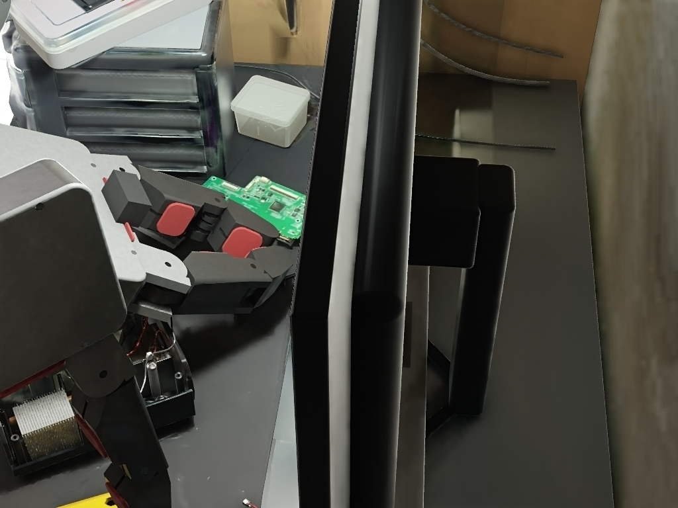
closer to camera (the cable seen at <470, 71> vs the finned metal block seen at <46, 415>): the finned metal block
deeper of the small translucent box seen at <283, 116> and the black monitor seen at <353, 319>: the small translucent box
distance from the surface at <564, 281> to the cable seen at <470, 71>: 30.1 centimeters
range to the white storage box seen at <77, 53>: 111.8 centimeters
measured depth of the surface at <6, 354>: 75.5 centimeters
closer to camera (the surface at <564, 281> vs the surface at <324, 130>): the surface at <324, 130>
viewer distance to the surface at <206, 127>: 120.3 centimeters
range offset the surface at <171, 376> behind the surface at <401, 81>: 26.6 centimeters
